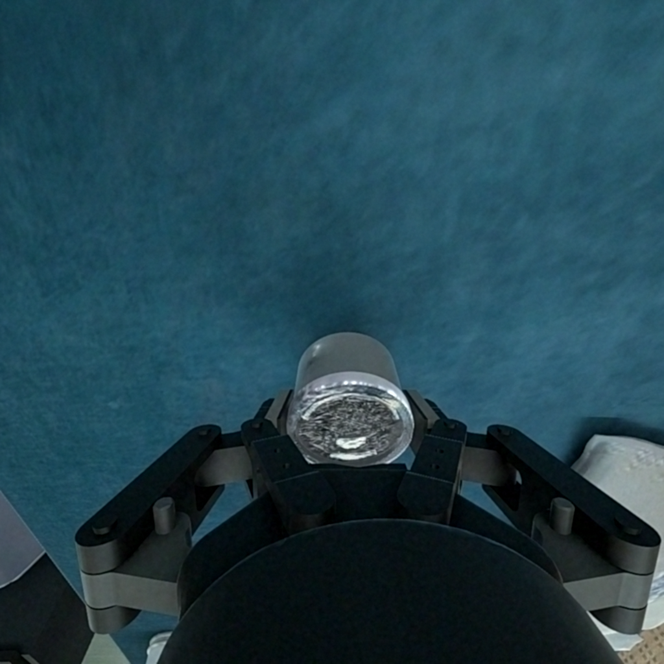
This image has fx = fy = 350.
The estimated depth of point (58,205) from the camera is 6.8in.
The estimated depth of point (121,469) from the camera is 10.8in.
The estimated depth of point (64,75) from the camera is 5.8in.
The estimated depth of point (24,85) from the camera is 5.8in.
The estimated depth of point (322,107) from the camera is 6.1in.
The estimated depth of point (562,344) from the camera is 8.8in.
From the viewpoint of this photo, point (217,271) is 7.6in away.
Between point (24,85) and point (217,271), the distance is 4.2in.
